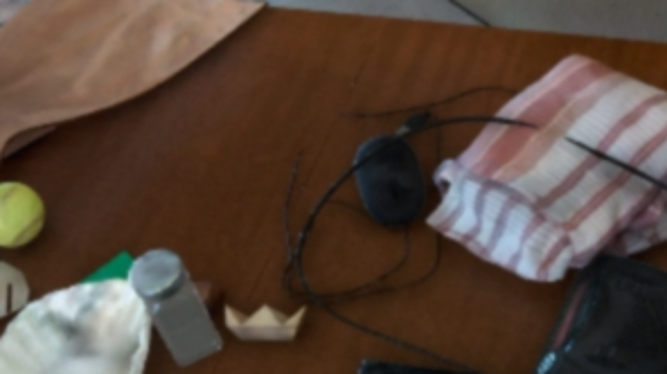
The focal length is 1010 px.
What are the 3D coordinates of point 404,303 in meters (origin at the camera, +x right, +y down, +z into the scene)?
(0.061, 0.100, 0.867)

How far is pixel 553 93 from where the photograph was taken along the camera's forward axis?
87.6cm

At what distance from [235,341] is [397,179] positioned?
0.207 m

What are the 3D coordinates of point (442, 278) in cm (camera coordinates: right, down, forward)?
(9.5, 7.9, 87.7)

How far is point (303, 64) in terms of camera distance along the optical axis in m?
1.096

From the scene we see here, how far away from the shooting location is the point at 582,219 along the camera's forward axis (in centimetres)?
81.0

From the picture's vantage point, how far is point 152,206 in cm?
99.8

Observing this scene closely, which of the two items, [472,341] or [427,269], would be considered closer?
[472,341]

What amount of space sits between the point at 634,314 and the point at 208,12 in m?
0.633

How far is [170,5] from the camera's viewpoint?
47.20 inches

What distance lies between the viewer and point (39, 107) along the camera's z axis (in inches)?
42.96

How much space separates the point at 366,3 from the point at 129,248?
154.7 cm

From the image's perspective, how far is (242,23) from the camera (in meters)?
1.153

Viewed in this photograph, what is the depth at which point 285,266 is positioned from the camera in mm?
917

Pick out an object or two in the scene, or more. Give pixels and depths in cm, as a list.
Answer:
- striped cloth (575, 194): 82.5 cm
- brown sheet (86, 39): 118.3 cm
- white fluted dish (91, 336): 89.3 cm

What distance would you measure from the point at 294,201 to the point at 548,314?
0.269 meters
